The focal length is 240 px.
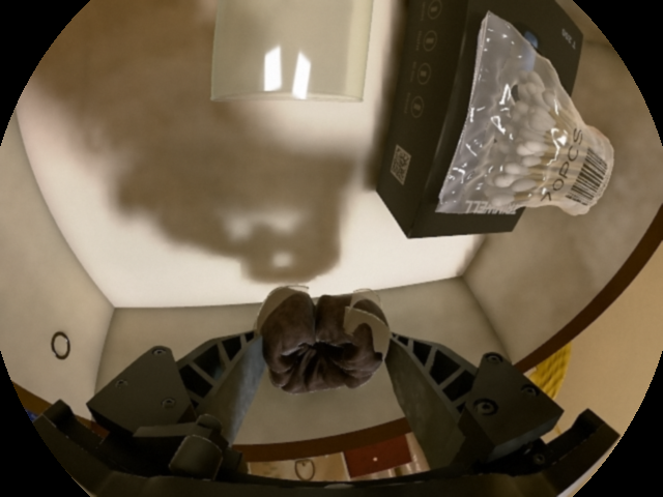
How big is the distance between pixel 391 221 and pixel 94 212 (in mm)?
187

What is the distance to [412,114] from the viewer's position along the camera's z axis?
8.1cm

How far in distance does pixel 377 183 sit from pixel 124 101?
0.13m

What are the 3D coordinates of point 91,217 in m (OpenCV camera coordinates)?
(-0.146, -0.019, 0.092)

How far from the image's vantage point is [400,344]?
0.276 ft

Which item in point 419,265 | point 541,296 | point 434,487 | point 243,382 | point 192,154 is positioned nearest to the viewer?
point 434,487

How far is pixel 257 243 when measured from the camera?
13.7 cm

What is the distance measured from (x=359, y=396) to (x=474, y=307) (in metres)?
0.13

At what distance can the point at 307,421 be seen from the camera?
0.384ft

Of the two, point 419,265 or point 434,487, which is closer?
point 434,487

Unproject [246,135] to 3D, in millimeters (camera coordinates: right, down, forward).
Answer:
(-38, -50, 93)

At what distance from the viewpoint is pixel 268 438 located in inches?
4.18

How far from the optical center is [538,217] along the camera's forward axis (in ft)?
0.41

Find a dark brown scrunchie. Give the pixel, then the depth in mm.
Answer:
(344, 326), 88 mm

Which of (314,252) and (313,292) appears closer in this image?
(314,252)

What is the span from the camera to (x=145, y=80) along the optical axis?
0.199 feet

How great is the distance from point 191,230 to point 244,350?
82 millimetres

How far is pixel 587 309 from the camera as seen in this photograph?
84 millimetres
